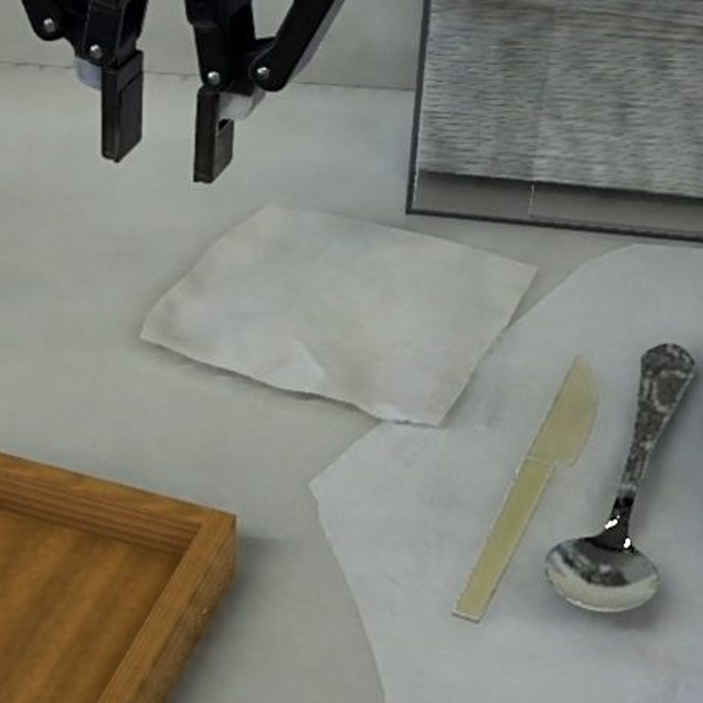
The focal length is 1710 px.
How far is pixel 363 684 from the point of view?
1.678ft

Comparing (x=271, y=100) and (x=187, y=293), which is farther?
(x=271, y=100)

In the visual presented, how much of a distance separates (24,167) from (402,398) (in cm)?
22.8

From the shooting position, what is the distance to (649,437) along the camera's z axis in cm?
60.0

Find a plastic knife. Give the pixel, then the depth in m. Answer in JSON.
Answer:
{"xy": [567, 418], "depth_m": 0.615}

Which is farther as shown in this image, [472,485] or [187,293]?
[187,293]

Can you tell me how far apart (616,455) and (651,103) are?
0.182 meters

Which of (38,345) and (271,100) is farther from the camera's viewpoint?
(271,100)

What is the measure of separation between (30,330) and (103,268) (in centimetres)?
5.0

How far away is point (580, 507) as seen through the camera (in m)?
0.580

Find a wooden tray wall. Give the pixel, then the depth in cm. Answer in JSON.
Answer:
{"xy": [24, 488], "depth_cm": 54.3}

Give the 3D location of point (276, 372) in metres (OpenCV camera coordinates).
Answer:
(-0.027, 0.008, 0.624)

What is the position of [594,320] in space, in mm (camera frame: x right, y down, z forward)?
(95, -12, 671)

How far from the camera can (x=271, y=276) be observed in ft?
2.244

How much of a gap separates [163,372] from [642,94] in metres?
0.238

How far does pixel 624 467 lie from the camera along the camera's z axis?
599mm

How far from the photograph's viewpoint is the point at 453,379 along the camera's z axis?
629 millimetres

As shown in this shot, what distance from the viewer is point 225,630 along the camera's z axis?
1.725ft

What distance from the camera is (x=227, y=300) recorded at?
0.669m

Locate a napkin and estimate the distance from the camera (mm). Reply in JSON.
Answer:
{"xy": [355, 306], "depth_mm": 669}
